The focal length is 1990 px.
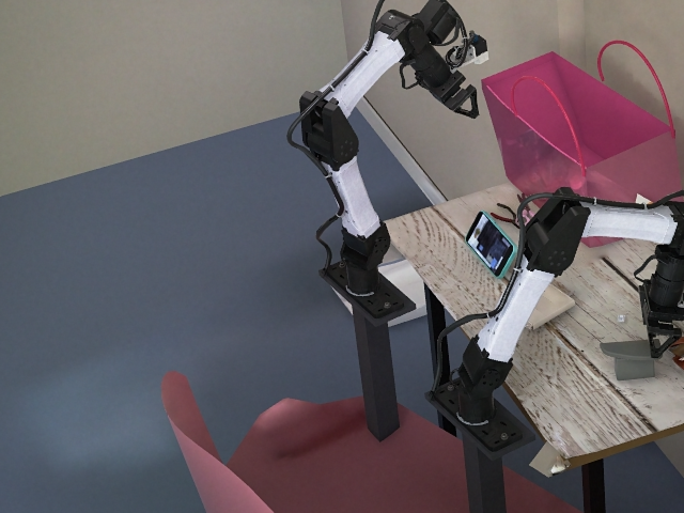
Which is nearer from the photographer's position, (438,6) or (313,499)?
(438,6)

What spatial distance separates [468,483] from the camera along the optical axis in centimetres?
372.0

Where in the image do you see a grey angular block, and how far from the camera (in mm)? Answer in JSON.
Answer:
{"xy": [635, 358], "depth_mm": 3623}

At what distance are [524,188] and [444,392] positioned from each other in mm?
693

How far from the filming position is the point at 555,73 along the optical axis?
4317 mm

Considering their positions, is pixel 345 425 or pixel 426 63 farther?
pixel 345 425

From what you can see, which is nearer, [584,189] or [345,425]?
[584,189]

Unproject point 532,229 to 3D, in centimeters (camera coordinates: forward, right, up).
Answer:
(343.9, 33.0, 4.7)

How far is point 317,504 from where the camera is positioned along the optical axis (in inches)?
159.22

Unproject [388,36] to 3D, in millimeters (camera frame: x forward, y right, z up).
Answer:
(3718, 87, 411)

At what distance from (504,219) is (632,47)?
0.44 metres

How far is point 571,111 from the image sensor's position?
4323 mm

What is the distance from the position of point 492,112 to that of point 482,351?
87.0 centimetres

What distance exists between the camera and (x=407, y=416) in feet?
13.72

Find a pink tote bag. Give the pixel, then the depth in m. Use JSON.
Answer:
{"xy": [607, 131], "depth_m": 4.229}

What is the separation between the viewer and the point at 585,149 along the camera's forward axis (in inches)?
170.30

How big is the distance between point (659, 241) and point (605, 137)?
0.82 m

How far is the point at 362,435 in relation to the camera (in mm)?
4191

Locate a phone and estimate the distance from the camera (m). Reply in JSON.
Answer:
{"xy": [500, 257], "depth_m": 3.965}

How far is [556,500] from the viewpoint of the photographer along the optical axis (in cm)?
391.4
